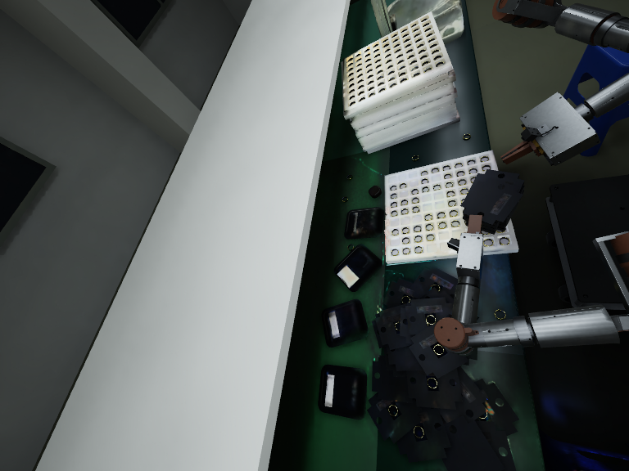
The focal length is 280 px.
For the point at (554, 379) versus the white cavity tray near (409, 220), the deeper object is the point at (554, 379).
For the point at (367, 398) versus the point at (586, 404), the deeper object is the point at (586, 404).
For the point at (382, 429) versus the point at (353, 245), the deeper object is the point at (353, 245).
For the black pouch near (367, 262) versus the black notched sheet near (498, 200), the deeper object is the black pouch.
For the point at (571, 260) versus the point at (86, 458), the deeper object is the point at (571, 260).
